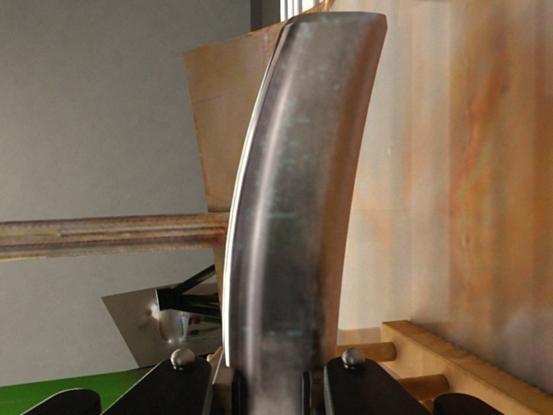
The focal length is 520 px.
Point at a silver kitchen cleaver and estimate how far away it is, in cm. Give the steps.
Position in the image: (296, 118)
Endpoints: (232, 201), (349, 220)
Apparent size = √((349 - 232)² + (220 - 201)²) = 119 px
Actual size ≈ 2.7 cm
Depth = focal length × actual size / apparent size = 520 × 2.7 / 119 = 11.8 cm
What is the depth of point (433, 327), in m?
0.247
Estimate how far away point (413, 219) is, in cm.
26.2
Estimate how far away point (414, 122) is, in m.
0.259
